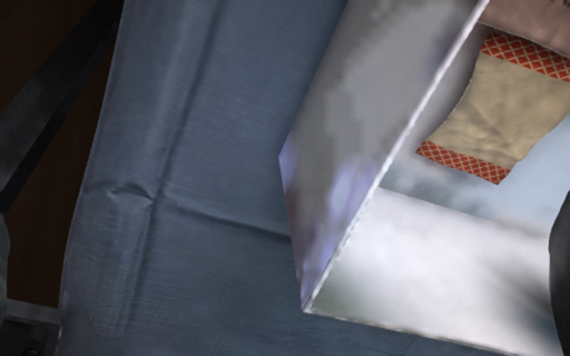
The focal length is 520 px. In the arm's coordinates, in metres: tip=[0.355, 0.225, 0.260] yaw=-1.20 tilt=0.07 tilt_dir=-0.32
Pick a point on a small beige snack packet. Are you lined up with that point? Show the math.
Small beige snack packet: at (508, 112)
Spot straight below the gripper: above the picture
Gap right in the picture: about 0.118 m
Gap up in the picture: about -0.063 m
Picture right, in the arm's axes = (cos(yaw), sin(yaw)) = (cos(-1.20), sin(-1.20)) = (0.362, -0.932)
Picture up, in the arm's axes = (-sin(yaw), cos(yaw)) = (0.932, 0.362)
Move = gap right * picture right + gap up * picture up = 0.118 * (0.362, -0.932) + (-0.063) * (0.932, 0.362) = (-0.016, -0.133) m
Target = tip + move = (0.355, 0.225) + (-0.016, -0.133) = (0.339, 0.092) m
Length of the move = sqrt((-0.016)^2 + (-0.133)^2) = 0.134 m
Lined up (within 0.02 m)? 0.134 >= 0.02, so no
